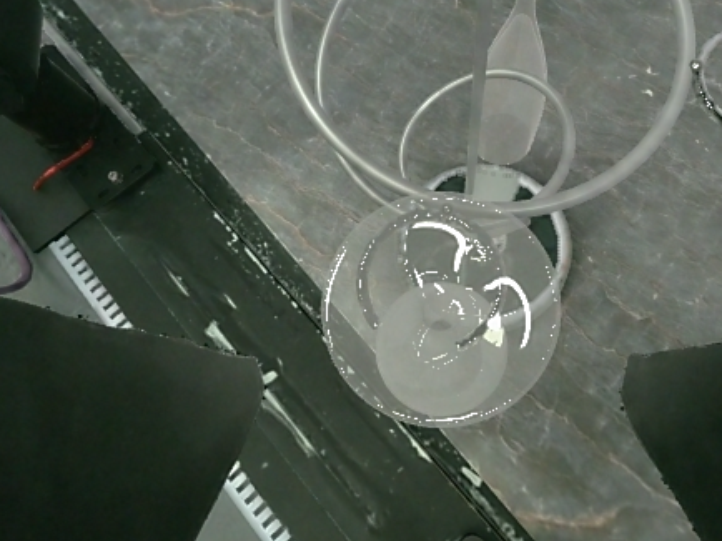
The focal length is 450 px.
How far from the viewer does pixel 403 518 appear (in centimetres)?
33.1

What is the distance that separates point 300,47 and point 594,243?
349mm

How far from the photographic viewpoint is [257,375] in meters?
0.111

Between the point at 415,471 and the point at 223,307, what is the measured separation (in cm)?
21.0

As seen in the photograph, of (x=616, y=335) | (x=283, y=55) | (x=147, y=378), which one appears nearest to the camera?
(x=147, y=378)

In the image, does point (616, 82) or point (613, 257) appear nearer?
point (613, 257)

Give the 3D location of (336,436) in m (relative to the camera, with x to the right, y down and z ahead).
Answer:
(-0.016, 0.130, 0.358)

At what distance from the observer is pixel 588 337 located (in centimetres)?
34.2

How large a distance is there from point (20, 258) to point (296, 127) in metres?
0.259

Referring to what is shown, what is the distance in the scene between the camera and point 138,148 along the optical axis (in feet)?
1.513

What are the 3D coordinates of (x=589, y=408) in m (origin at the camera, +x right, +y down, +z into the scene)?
(0.178, 0.107, 0.326)

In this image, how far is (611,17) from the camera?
42.5 cm

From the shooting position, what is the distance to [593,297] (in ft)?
1.148

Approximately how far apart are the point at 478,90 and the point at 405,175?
2.88 inches

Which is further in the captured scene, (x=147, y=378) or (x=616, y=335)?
(x=616, y=335)

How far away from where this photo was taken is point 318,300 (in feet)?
1.351

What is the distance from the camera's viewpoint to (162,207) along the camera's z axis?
451 millimetres

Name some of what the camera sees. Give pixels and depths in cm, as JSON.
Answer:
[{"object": "clear wine glass", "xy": [438, 283], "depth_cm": 13.7}, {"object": "silver wine glass rack", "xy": [496, 185], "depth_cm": 37.0}]
